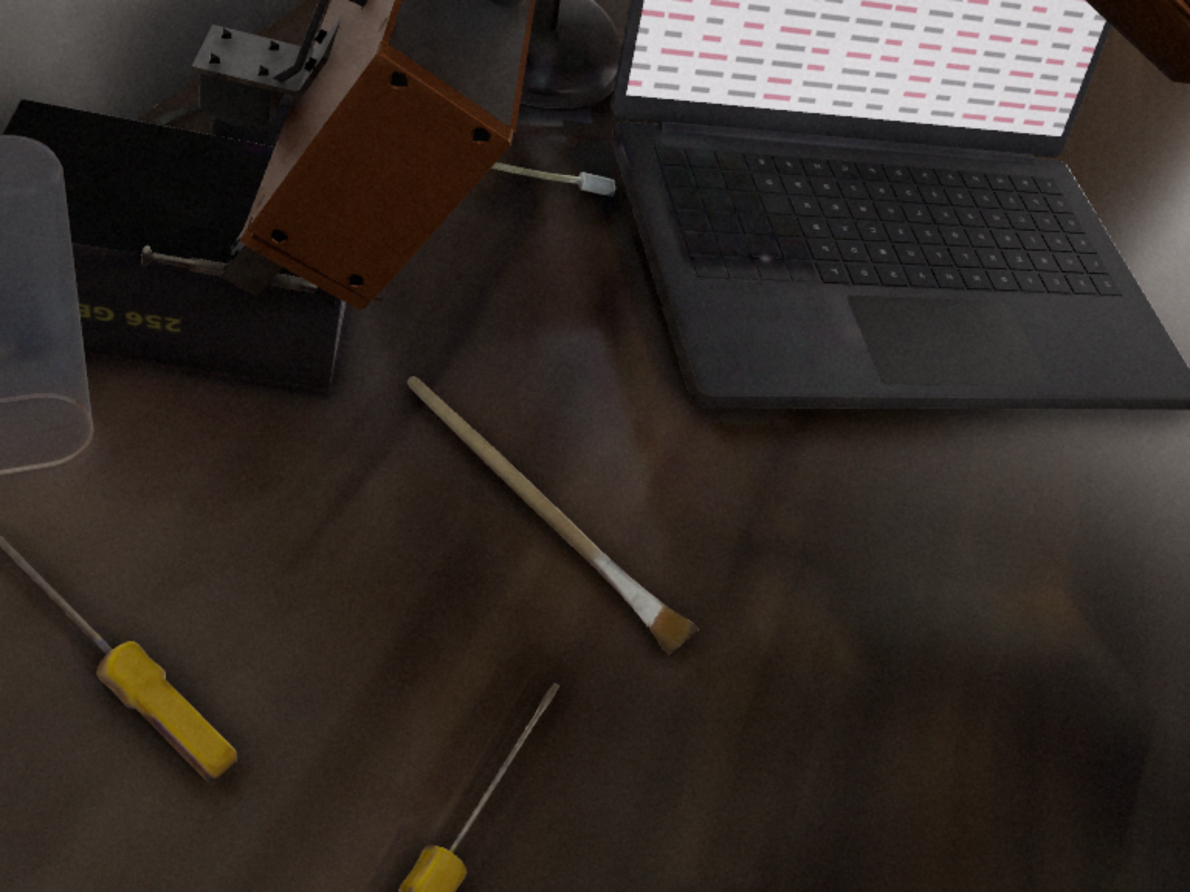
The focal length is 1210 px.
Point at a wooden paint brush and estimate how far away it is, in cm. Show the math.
Pixel: (662, 626)
Edge pixels: (446, 404), (684, 642)
Apparent size = sqrt((684 - 446)^2 + (642 - 404)^2) = 337 px
Real size ≈ 15.2 cm
Depth = focal length * real size / apparent size = 1210 * 15.2 / 337 = 54.6 cm
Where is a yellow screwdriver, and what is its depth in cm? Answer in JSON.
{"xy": [439, 866], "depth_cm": 40.0}
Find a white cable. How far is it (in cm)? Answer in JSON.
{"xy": [605, 188], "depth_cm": 68.8}
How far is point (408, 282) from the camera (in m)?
0.61
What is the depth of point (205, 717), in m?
0.43
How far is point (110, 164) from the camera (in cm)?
51.5
